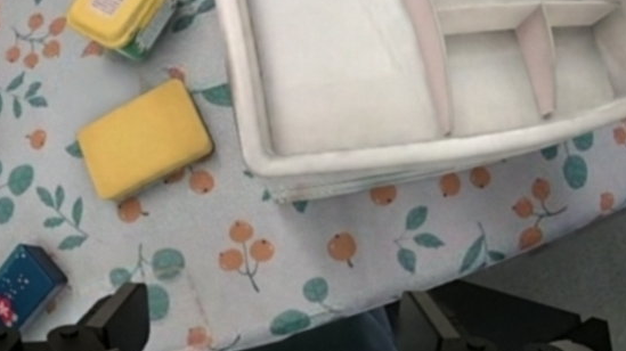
You're trying to reach the yellow sponge located at (145,149). Move left or right? left
how far in front of the tool tip is the yellow sponge located at (145,149), along the approach
(in mm) Leave out the unit. 232
Looking at the image, is the dark blue pencil case located at (62,283) situated on the gripper's left or right? left
